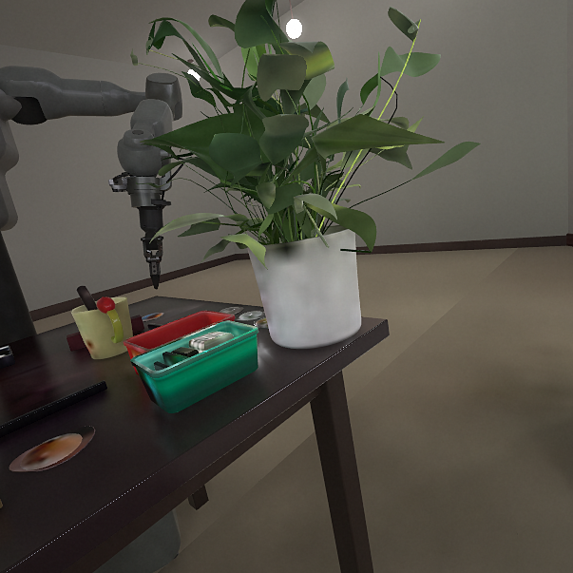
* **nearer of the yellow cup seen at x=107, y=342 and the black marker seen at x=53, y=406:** The black marker.
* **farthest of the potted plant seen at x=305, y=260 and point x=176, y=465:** The potted plant seen at x=305, y=260.
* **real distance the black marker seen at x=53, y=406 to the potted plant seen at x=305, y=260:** 38 centimetres.
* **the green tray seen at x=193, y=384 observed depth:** 43 centimetres.
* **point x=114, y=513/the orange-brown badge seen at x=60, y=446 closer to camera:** Point x=114, y=513.
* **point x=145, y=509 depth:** 33 centimetres.
